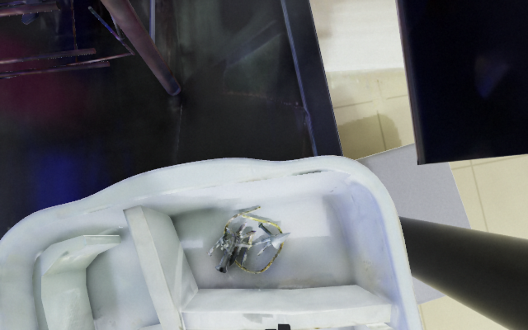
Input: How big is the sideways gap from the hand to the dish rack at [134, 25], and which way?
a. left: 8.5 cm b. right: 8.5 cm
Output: a
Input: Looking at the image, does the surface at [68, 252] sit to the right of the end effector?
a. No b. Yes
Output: a
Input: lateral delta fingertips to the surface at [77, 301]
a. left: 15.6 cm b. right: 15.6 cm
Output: a
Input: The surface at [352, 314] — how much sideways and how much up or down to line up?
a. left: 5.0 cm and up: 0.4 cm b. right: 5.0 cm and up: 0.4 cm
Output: b
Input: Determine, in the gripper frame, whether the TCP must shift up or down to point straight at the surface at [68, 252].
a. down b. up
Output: b
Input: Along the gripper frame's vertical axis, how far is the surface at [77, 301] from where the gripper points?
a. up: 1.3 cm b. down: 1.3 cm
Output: b
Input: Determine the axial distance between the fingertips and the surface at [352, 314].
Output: 1.0 cm
